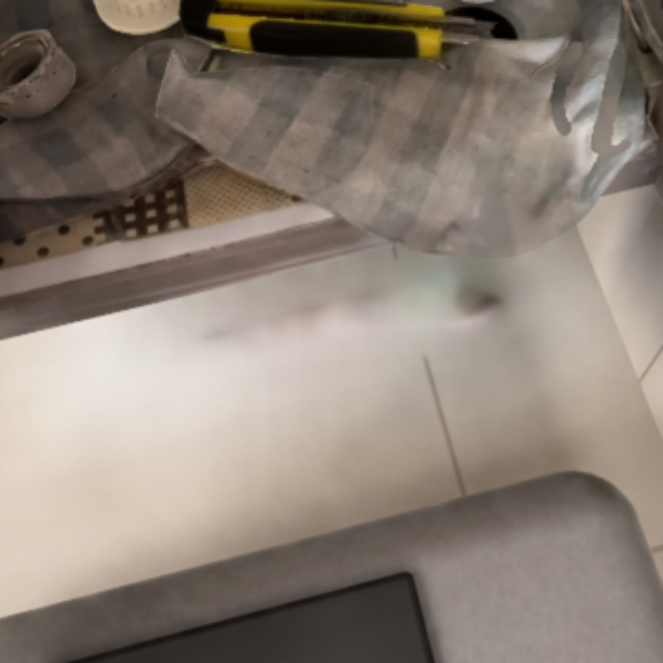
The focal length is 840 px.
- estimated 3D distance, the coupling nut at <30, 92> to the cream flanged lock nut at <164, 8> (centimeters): 9.3
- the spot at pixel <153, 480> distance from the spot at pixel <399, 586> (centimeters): 31.1
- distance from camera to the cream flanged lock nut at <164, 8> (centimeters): 47.6
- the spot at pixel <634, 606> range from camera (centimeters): 44.3
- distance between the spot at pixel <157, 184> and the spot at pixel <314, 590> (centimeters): 23.3
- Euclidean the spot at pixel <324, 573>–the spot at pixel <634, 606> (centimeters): 16.6
